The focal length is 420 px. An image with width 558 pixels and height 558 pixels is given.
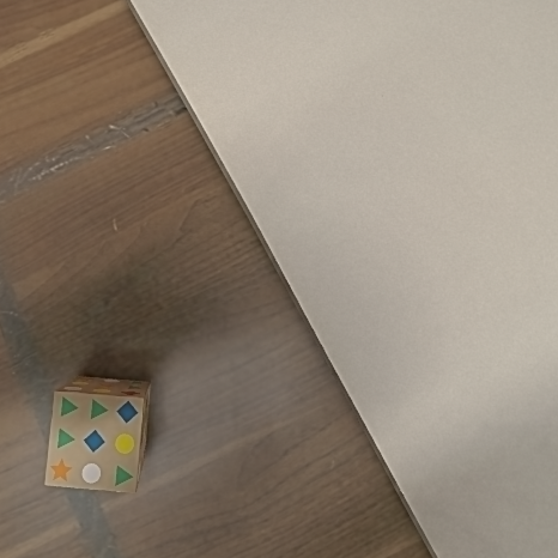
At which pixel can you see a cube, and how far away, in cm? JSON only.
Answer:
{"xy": [111, 431], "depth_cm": 23.3}

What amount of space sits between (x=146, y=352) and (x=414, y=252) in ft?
0.67

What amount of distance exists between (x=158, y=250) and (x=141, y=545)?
0.674 feet

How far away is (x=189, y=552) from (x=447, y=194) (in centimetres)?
31.1

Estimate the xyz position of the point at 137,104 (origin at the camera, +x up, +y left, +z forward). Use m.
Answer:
(0.138, 0.115, 0.301)

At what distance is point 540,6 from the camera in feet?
1.21

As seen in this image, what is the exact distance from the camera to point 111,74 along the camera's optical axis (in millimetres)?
298

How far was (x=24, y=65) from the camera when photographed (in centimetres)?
28.1

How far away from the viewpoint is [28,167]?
10.93 inches

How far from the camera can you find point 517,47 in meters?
0.36

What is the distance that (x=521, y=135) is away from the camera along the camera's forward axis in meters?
0.36

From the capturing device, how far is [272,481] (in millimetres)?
308

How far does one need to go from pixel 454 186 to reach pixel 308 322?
5.75 inches

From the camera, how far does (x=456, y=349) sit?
333 millimetres

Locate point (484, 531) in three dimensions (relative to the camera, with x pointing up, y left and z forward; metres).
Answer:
(-0.162, -0.121, 0.327)
